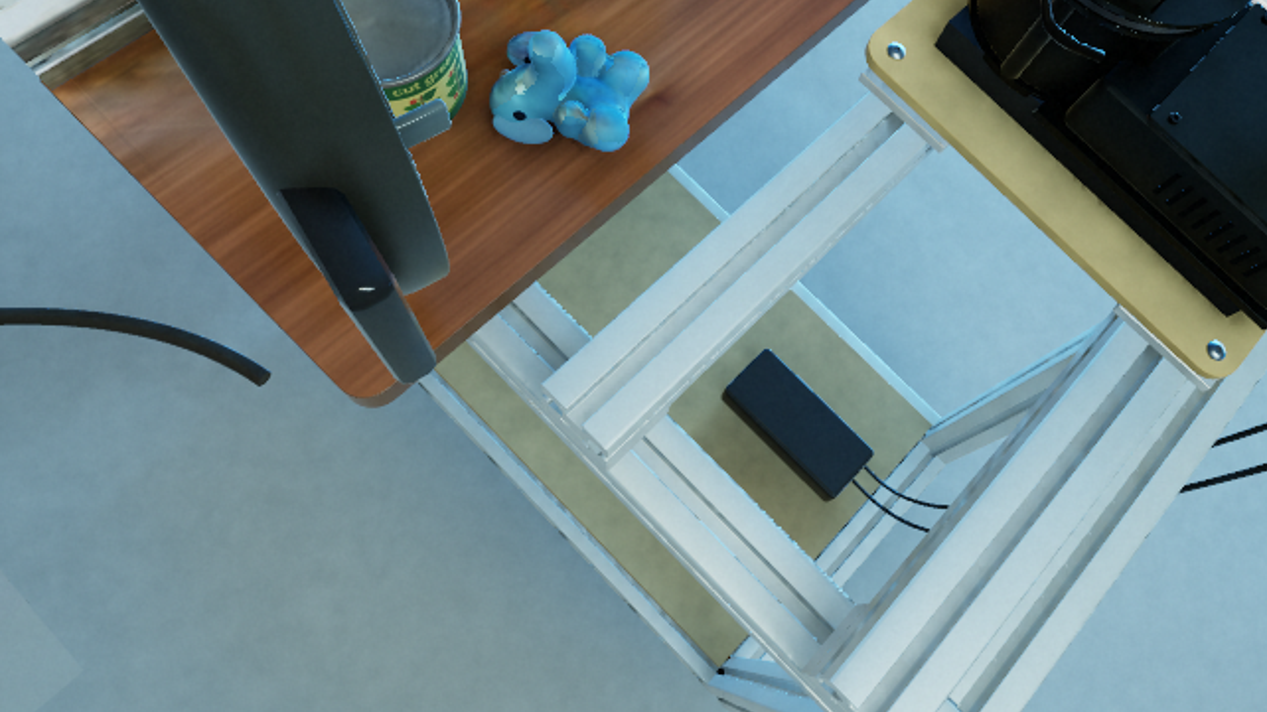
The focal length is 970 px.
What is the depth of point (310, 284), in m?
0.416
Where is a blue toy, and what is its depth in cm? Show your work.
Position in the image: (595, 81)
Opposite edges: (495, 81), (635, 99)
Span in the image = sqrt((635 - 495)**2 + (99 - 81)**2) = 141 px
Physical span ~ 6.3 cm
Distance = focal length * physical span / span in the image = 970 * 6.3 / 141 = 43.3 cm
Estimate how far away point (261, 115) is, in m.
0.159
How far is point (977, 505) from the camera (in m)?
0.391
